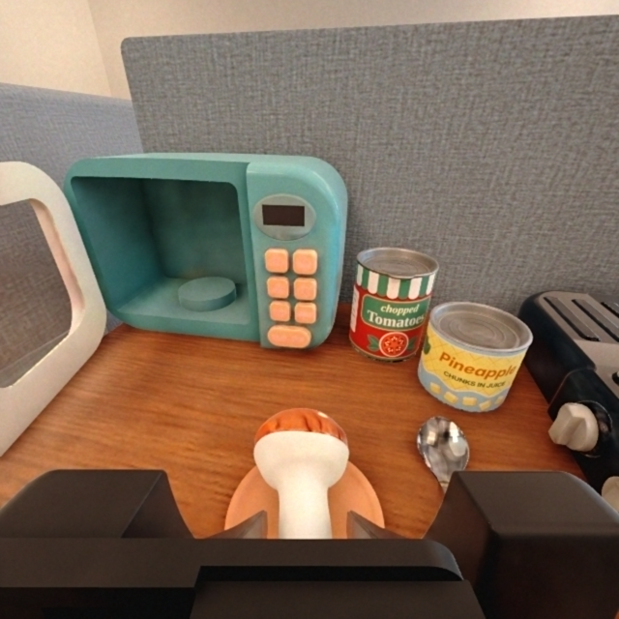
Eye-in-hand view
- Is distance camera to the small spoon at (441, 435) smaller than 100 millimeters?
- no
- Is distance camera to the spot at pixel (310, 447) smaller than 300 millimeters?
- yes
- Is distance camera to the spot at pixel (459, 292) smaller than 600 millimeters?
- yes
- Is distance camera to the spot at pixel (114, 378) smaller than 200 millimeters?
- no
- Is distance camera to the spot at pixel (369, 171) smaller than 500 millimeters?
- yes
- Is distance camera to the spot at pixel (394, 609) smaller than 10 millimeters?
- no
